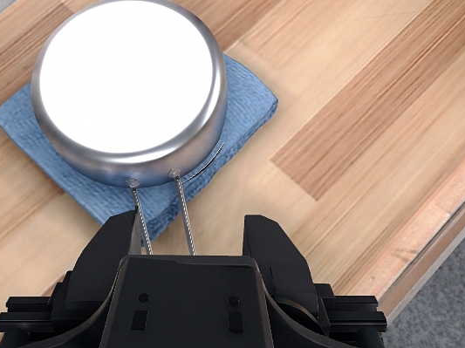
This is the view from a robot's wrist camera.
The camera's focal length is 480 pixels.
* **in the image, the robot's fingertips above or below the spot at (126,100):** below
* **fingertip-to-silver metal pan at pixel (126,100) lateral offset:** left by 1.2 inches
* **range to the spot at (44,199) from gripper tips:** 4.0 inches
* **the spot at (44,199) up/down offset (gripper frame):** down by 0.8 inches
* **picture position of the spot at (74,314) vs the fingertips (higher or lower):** lower
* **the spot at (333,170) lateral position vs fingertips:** right by 2.6 inches
